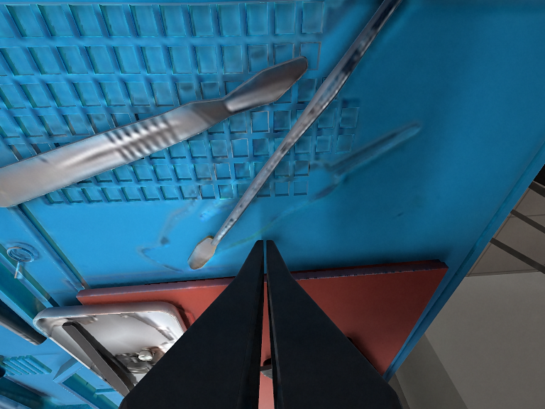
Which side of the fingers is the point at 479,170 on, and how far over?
Maybe 9.3 centimeters to the right.
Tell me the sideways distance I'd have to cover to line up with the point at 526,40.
Something like 8.4 centimeters to the right.
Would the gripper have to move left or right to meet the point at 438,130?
I'd say right.
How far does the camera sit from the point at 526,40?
I'd say 7.2 centimeters.
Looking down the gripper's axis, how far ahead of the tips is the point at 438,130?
The point at 438,130 is 0.6 centimeters ahead.
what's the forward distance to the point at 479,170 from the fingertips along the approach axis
0.7 centimeters in the pointing direction.
